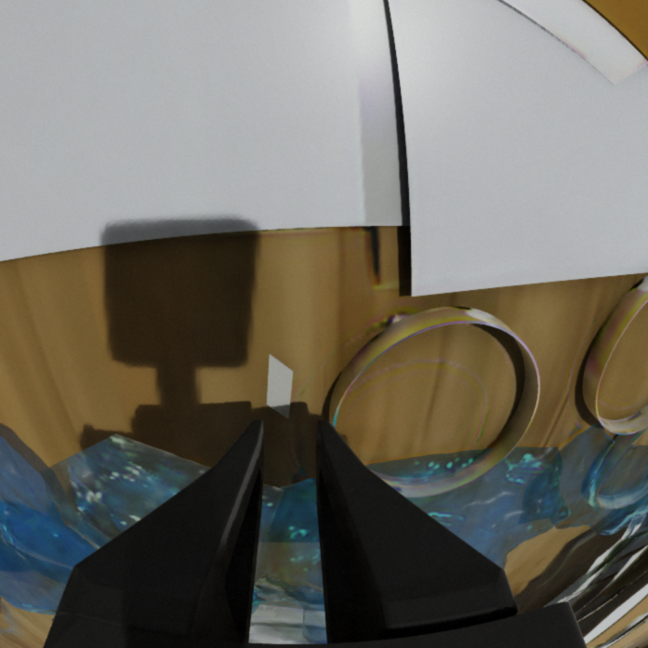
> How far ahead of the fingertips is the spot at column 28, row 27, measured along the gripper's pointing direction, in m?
0.017m.
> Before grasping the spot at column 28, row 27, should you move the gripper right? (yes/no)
No
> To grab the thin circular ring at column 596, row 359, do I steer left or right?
I'd say right.
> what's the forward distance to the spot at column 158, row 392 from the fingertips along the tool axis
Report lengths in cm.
Estimated 1.9cm.
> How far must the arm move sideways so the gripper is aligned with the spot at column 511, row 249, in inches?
Roughly 2.6in to the right for the spot at column 511, row 249.
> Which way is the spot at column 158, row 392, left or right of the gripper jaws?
It's left for the spot at column 158, row 392.
